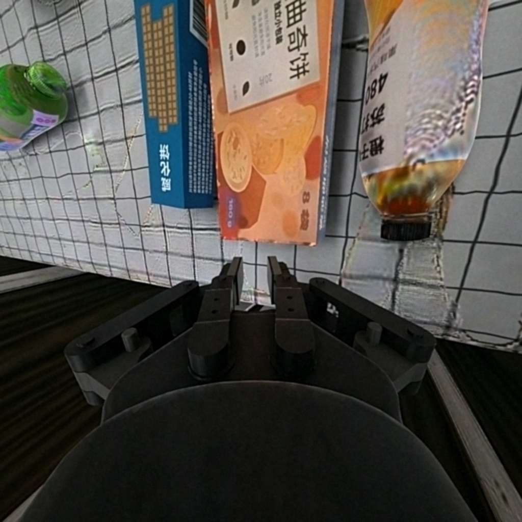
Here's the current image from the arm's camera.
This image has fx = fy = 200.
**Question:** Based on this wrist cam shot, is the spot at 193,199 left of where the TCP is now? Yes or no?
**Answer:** Yes.

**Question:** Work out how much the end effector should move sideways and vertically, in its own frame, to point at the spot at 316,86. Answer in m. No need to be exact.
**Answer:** Move the gripper 0.04 m to the right and 0.12 m up.

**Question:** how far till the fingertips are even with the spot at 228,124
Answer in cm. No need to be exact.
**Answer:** Approx. 5 cm.

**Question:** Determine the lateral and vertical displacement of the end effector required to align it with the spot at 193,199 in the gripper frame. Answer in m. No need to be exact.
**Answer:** In the gripper's own frame, pointing the fingers straight at the spot at 193,199 calls for a shift of 0.06 m to the left and 0.05 m up.

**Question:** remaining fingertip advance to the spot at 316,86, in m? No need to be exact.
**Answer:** That'd be 0.02 m.

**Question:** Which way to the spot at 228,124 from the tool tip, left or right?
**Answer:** left

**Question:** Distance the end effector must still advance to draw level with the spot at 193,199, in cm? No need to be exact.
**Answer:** Something like 7 cm.

